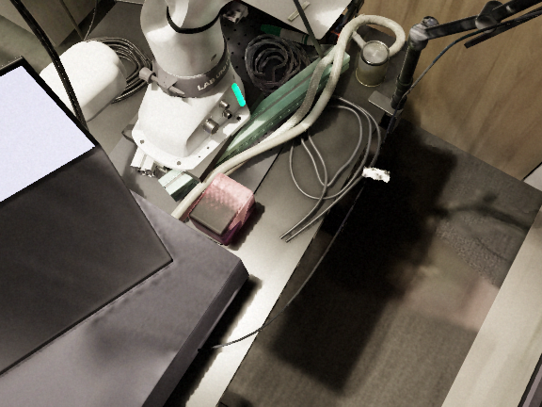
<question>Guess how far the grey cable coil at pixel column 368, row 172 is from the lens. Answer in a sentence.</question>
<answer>Along the camera's viewing axis, the grey cable coil at pixel column 368, row 172 is 87 cm out.</answer>
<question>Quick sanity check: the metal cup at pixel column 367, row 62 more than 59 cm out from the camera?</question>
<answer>Yes</answer>
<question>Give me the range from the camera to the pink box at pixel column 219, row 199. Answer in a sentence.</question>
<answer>The pink box at pixel column 219, row 199 is at a depth of 82 cm.</answer>
